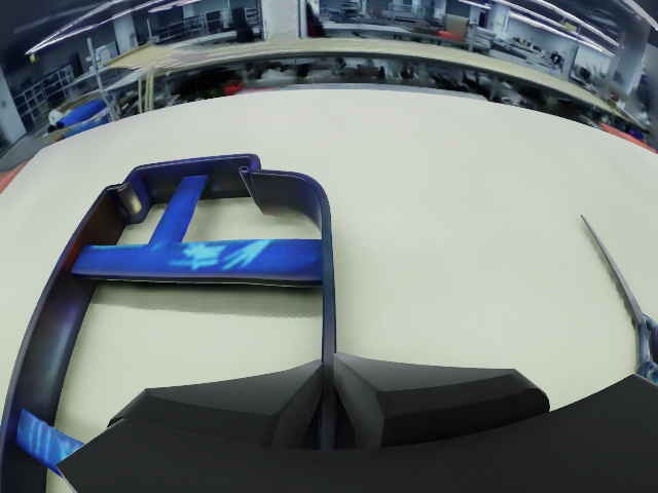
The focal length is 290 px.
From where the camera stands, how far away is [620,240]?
16.4 cm

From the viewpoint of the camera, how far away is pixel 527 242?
6.37 inches

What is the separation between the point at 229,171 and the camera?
0.165m

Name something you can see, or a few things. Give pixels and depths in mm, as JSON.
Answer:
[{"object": "blue handled scissors", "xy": [642, 324], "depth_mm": 105}]

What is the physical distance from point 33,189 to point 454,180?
47.4 centimetres

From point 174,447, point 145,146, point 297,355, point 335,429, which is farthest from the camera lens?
point 145,146

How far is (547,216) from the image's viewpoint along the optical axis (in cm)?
18.0

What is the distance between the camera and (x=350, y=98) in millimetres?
310

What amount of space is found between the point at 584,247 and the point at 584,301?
0.186 ft

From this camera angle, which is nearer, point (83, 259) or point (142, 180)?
point (83, 259)

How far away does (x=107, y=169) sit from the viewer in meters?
0.226

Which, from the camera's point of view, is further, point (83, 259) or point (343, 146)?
point (343, 146)

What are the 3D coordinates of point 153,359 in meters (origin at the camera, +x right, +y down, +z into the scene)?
(-0.084, 0.055, 0.113)

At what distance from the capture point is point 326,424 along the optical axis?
0.070 meters

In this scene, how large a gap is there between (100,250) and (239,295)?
86mm

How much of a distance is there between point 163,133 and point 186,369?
26.8 cm

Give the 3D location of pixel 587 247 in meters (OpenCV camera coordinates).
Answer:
(0.202, 0.000, 0.160)

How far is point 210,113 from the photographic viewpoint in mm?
292
